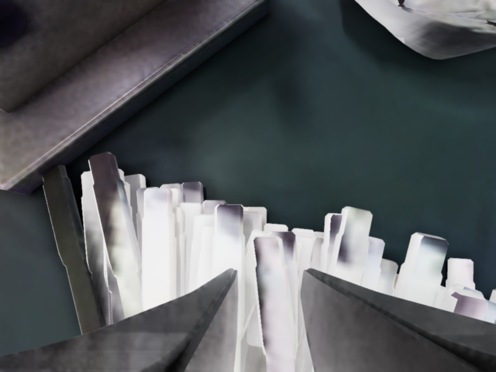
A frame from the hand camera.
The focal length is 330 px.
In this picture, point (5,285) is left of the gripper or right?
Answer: Left for point (5,285).
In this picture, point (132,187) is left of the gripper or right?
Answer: Left for point (132,187).
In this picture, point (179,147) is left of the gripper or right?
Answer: Left for point (179,147).
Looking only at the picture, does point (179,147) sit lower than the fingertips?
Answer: No.
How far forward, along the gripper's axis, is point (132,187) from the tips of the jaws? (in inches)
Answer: 2.3 inches in the pointing direction.
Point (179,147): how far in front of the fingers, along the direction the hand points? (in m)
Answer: 0.079 metres from the fingertips.
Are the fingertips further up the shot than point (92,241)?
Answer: No.
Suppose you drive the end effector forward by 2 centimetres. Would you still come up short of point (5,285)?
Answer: Yes.
